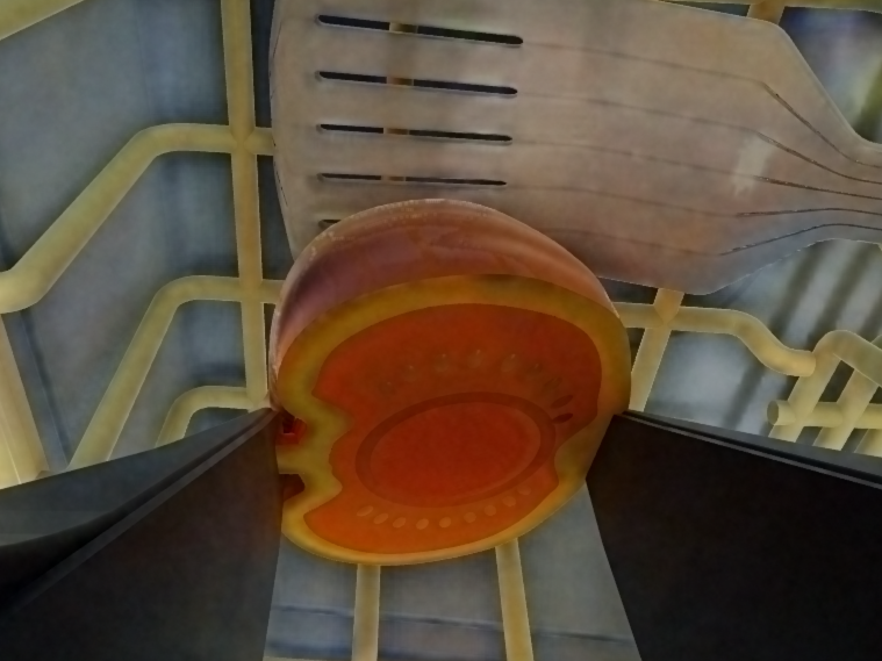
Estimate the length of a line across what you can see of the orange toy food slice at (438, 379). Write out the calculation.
Actual span ≈ 4.2 cm
Endpoints: (269, 395), (630, 361)
Span in pixels = sqrt((630 - 269)^2 + (395 - 361)^2) = 363 px
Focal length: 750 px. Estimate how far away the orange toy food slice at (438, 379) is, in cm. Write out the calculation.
Depth = focal length * actual span / span in pixels = 750 * 4.2 / 363 = 8.7 cm
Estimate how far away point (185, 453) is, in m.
0.060
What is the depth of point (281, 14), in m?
0.106
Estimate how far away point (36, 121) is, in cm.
9.2
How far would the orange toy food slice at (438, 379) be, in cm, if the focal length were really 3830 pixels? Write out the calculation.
Depth = focal length * actual span / span in pixels = 3830 * 4.2 / 363 = 44.3 cm
